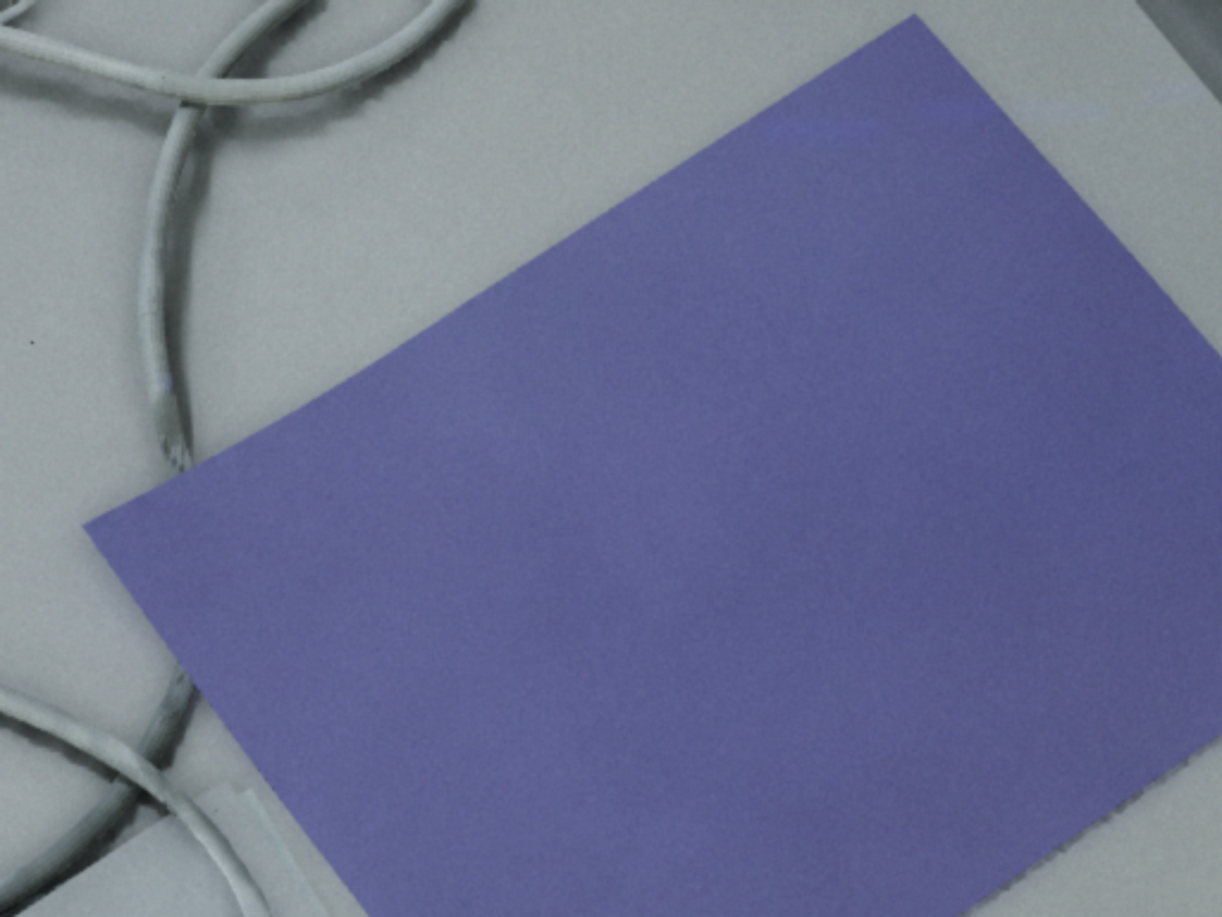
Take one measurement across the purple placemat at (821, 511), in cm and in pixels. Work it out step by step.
Real size ≈ 32.9 cm
Endpoints: (322, 857), (1156, 281)
Size in pixels = √((1156 − 322)² + (857 − 281)²) = 1014 px
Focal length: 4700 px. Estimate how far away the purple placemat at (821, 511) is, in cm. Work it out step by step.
Depth = focal length × real size ÷ size in pixels = 4700 × 32.9 ÷ 1014 = 152.5 cm
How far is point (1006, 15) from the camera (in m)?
1.554
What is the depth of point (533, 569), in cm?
147.2
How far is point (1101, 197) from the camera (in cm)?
152.5
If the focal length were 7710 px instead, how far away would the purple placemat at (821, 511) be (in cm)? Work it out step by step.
Depth = focal length × real size ÷ size in pixels = 7710 × 32.9 ÷ 1014 = 250.2 cm
